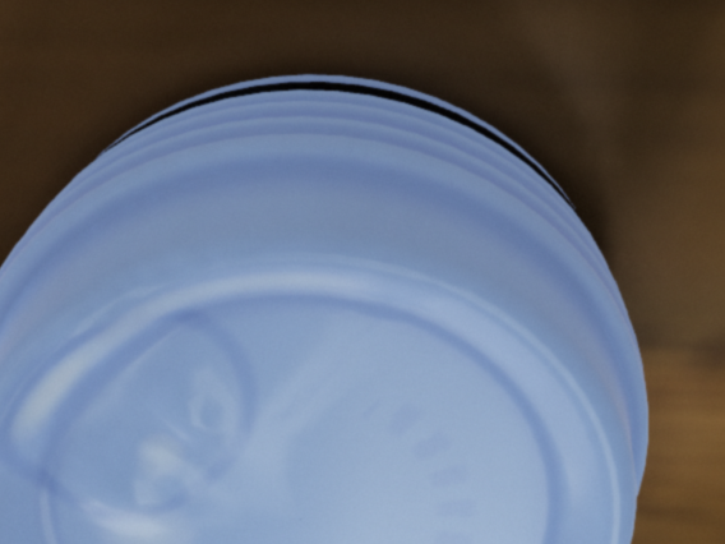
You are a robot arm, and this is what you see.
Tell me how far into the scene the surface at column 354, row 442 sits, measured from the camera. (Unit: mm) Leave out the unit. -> 101
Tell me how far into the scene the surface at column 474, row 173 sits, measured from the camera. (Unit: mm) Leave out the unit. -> 100
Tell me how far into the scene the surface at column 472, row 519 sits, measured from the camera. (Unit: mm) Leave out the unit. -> 105
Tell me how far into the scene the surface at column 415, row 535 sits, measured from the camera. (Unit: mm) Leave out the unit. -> 106
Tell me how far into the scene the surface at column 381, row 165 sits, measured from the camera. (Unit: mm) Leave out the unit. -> 96
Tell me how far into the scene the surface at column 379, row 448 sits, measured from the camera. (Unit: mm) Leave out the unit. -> 101
